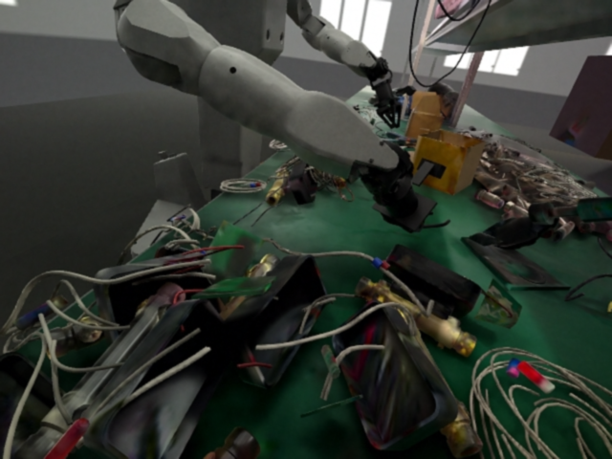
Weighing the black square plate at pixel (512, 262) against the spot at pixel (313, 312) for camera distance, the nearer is the spot at pixel (313, 312).
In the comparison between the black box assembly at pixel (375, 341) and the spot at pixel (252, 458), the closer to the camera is the spot at pixel (252, 458).
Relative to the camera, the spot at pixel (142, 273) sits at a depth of 29 cm.
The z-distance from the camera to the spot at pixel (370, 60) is 111 cm.
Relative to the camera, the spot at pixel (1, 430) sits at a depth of 25 cm.
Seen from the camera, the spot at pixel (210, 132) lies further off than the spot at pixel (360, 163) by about 56 cm.
